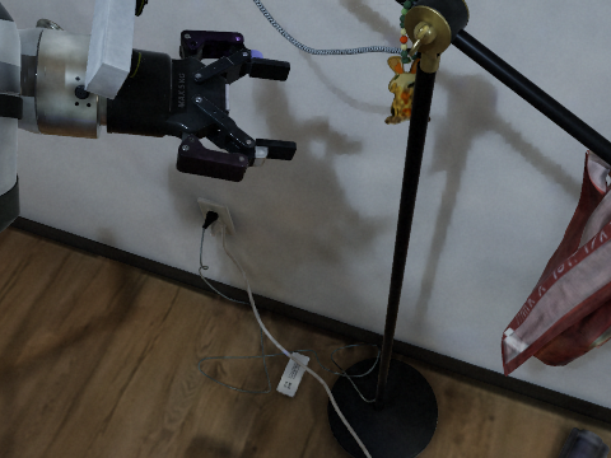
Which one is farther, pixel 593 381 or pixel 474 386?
pixel 474 386

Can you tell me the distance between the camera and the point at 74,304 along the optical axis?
71.77 inches

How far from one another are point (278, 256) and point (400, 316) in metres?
0.324

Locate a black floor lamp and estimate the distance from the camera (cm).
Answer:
(381,429), 151.9 cm

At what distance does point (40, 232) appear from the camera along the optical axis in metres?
1.947

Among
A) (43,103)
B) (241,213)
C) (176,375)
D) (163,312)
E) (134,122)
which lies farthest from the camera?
(163,312)

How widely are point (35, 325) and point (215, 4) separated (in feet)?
4.153

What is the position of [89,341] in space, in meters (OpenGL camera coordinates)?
(-0.605, -0.316, -1.752)

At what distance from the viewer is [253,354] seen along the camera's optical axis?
1.685 meters

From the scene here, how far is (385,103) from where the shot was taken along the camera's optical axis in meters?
0.916

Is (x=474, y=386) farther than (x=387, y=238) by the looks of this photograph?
Yes

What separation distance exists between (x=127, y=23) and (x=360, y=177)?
26.36 inches

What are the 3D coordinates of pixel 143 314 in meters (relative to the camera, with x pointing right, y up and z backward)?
(-0.464, -0.246, -1.784)

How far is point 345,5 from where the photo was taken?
80.1 centimetres

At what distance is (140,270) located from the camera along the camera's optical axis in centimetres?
186.9

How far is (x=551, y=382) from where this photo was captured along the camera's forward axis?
1.442 metres

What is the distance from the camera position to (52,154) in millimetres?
1481

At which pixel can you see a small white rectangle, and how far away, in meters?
[287,387], 1.611 meters

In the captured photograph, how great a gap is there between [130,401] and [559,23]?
4.554 feet
